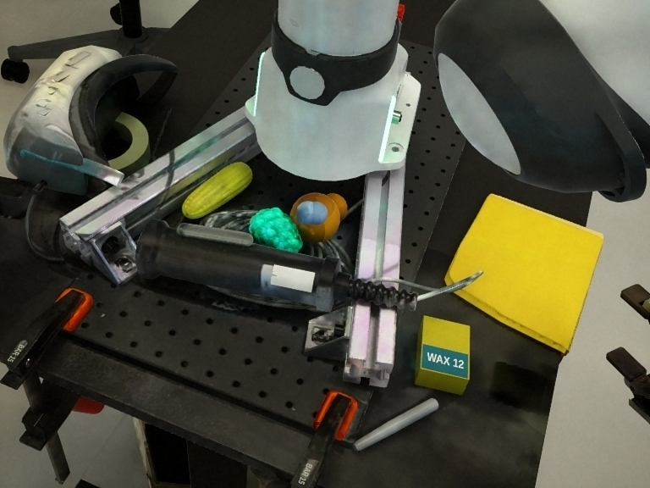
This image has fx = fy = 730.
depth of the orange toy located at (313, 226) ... 72 cm
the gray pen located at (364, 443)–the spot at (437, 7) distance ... 75 cm
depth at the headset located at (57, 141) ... 70 cm
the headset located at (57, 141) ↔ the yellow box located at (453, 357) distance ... 43 cm
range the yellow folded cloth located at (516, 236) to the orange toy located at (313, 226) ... 24 cm
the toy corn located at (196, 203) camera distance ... 74 cm
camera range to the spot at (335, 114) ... 70 cm
